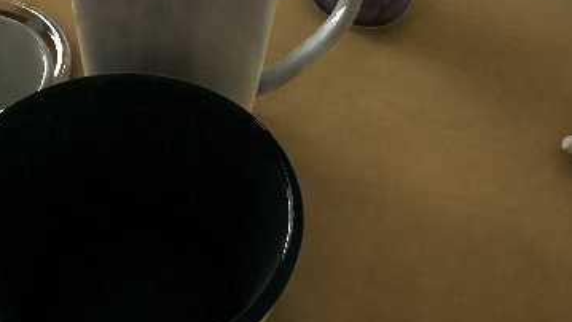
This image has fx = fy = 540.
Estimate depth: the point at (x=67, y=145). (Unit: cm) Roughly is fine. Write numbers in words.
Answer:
Nineteen centimetres.
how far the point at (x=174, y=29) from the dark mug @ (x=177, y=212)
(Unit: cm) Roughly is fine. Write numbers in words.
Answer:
Eight centimetres.
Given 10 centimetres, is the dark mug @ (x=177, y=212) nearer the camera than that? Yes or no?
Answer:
No.
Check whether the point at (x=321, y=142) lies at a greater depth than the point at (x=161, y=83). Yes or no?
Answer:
Yes.
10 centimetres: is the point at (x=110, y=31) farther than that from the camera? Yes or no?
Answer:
Yes.
